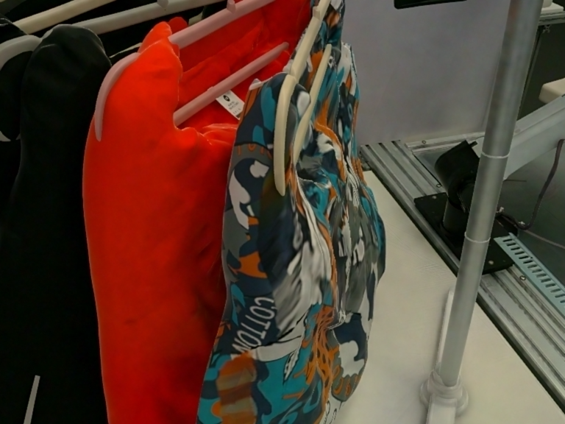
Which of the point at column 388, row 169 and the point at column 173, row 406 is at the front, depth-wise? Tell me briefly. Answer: The point at column 173, row 406.
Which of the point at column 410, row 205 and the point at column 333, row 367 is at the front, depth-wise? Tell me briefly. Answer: The point at column 333, row 367.
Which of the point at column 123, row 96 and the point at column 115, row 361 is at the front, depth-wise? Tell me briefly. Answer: The point at column 123, row 96.
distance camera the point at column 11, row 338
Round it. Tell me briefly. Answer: Looks like 19 inches.
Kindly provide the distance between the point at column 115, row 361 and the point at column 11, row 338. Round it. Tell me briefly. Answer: ~4 inches
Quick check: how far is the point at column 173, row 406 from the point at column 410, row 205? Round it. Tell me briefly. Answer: Looks like 25 inches.
